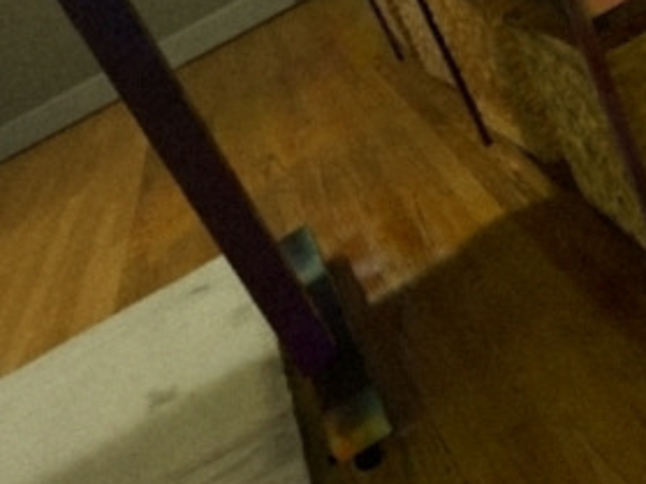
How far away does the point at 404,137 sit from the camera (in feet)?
6.55

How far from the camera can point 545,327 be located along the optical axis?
44.59 inches

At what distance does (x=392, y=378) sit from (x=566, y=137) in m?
0.44

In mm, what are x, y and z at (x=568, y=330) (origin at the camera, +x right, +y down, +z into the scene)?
(348, 125, 1102)

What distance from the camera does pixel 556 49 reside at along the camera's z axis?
2.973 feet

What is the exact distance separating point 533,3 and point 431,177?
862 millimetres

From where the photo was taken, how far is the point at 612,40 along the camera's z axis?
1.10 m

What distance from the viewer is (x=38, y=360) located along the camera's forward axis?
194.2 centimetres

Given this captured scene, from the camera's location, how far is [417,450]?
42.01 inches

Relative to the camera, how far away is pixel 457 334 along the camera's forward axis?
4.033 feet

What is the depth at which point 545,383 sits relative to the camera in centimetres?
104.1

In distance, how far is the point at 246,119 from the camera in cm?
281.6

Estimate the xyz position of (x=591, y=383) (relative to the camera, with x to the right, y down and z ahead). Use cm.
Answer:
(34.6, 18.2, 99.5)

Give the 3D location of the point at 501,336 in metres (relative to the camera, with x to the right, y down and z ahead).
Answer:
(0.265, 0.141, 1.168)
